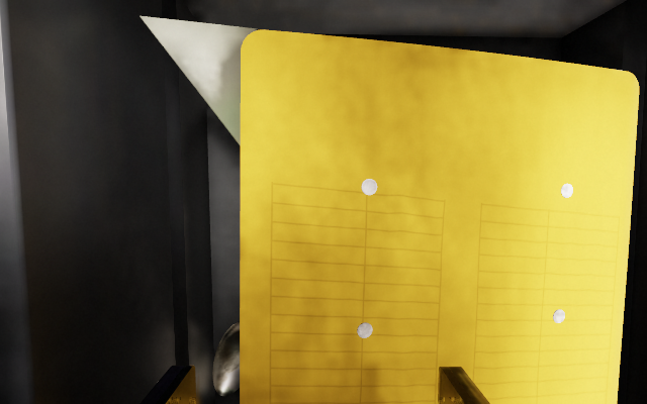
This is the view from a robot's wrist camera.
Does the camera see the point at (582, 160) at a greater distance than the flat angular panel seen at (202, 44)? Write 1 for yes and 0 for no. 1
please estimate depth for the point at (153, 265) 6.5in
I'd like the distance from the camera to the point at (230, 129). 5.8in
